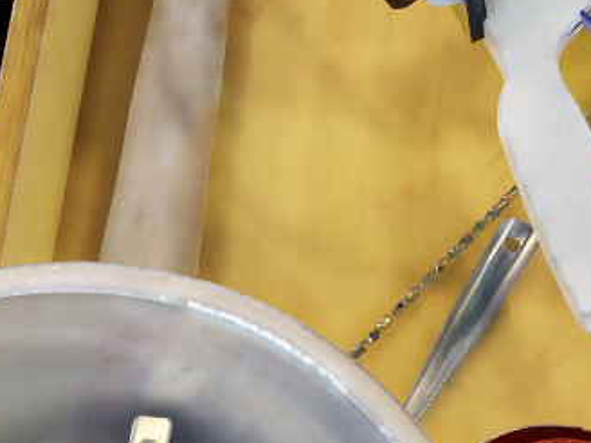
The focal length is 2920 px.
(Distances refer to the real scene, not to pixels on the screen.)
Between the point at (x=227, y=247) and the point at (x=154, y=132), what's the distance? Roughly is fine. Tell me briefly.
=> Roughly 0.05 meters.
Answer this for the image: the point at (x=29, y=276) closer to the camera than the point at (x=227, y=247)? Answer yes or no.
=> yes
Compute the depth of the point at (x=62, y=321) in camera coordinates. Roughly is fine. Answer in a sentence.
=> It's 0.68 meters away.
